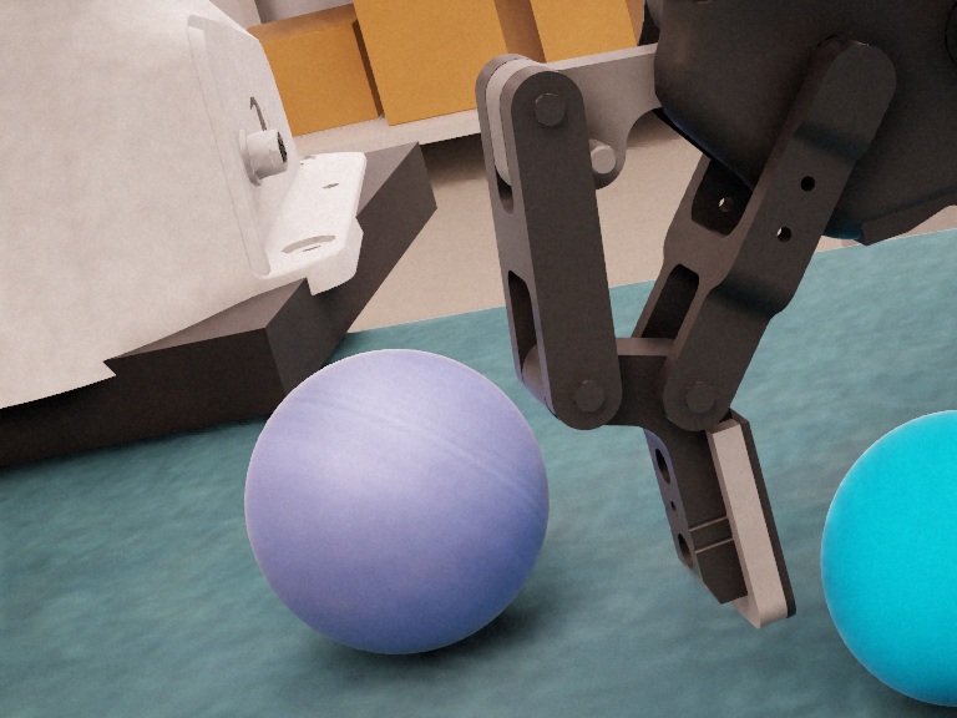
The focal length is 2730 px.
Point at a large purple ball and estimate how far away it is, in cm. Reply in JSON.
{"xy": [405, 552], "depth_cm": 54.1}
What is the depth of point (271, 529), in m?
0.55
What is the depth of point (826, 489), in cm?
60.3
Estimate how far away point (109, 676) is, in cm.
61.2
